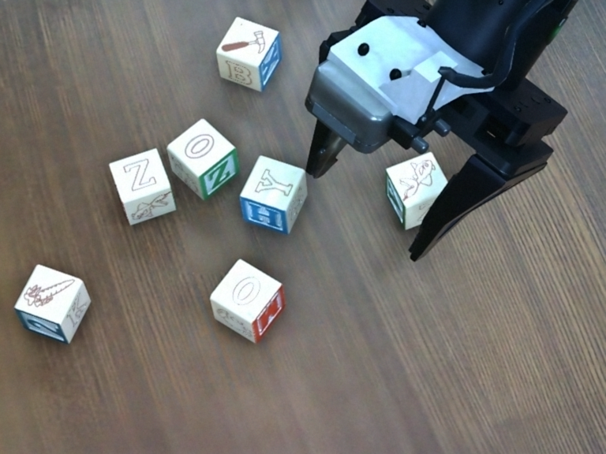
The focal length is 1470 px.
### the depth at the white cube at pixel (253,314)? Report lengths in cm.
around 82.6 cm

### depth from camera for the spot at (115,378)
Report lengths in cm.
around 84.5 cm

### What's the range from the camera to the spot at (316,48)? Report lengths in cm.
around 95.0 cm

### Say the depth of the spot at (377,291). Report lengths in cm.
around 86.3 cm

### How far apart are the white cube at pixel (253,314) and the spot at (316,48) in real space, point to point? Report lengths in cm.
around 20.9 cm

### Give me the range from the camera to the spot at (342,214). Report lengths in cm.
around 88.9 cm

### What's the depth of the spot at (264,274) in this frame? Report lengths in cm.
around 83.8 cm

